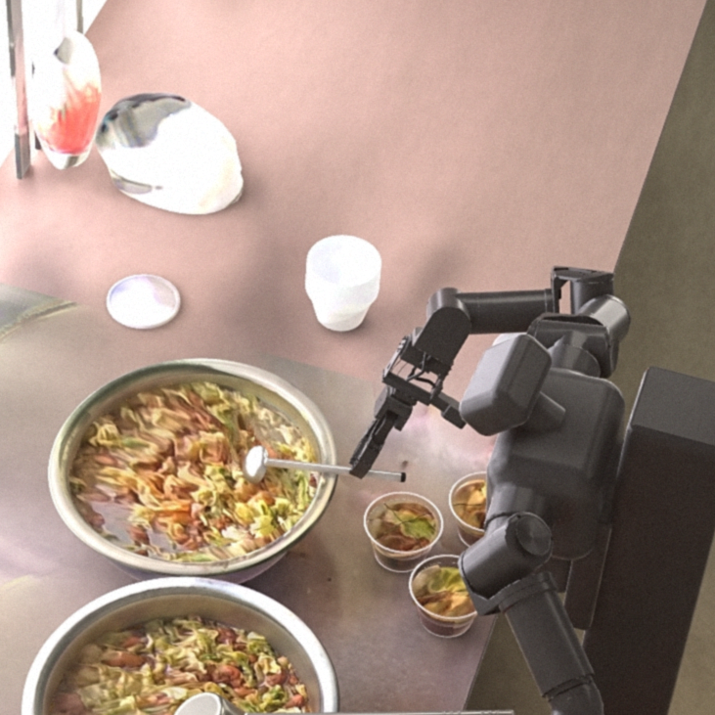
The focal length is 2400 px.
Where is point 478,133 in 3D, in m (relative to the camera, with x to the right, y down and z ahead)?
(0.268, -0.494, 5.292)

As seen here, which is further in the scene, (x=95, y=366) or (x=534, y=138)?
(x=534, y=138)

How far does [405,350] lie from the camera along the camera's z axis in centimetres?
425.6

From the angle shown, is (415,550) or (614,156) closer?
(415,550)

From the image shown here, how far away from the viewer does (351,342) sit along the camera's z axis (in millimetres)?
4821

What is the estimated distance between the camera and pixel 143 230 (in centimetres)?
501.4

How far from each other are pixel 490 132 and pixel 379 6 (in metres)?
0.496

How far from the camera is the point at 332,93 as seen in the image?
17.577 feet

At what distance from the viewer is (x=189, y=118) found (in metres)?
5.038

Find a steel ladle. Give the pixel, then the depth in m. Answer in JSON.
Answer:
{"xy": [259, 456], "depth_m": 4.366}

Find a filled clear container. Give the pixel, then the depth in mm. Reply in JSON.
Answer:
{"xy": [399, 494], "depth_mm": 4438}

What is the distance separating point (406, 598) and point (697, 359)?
1724mm

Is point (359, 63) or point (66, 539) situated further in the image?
point (359, 63)

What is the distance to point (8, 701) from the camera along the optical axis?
164.13 inches

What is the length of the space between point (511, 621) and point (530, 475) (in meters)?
0.229

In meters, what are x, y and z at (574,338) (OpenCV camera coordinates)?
(0.350, -0.030, 3.871)

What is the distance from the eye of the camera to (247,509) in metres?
4.343

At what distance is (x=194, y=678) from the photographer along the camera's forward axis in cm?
410.3

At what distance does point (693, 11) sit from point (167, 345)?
1652mm

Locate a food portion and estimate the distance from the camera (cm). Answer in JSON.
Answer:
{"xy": [162, 411], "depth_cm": 450.8}
